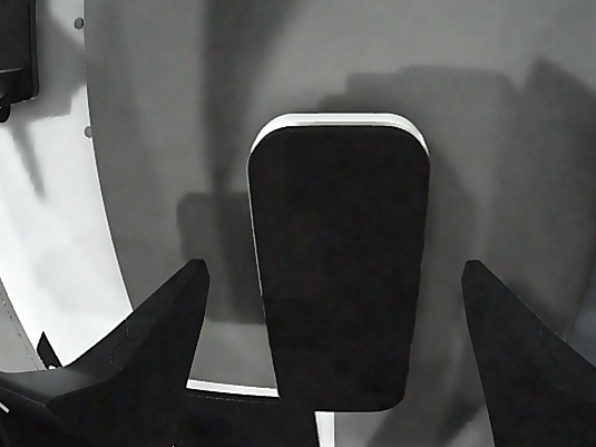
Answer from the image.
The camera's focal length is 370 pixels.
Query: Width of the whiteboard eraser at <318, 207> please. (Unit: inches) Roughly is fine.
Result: About 2 in, judging by the image.
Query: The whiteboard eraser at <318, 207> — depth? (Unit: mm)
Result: I'd estimate 115 mm.
